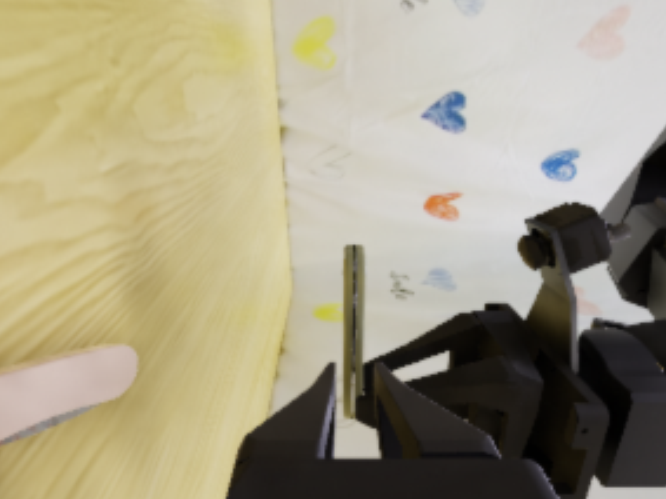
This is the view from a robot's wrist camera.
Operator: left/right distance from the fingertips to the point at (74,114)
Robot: 117 millimetres left
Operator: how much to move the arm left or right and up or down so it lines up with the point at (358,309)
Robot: 2 millimetres right, 22 millimetres up
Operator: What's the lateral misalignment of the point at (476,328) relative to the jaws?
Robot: 71 millimetres right
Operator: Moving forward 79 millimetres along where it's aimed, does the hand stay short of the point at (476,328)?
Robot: No
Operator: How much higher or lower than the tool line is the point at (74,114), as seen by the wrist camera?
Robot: 109 millimetres up
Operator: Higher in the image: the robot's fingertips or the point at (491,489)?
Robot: The robot's fingertips
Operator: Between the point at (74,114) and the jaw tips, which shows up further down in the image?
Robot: The jaw tips
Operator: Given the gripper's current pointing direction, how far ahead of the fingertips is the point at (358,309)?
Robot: Approx. 20 millimetres
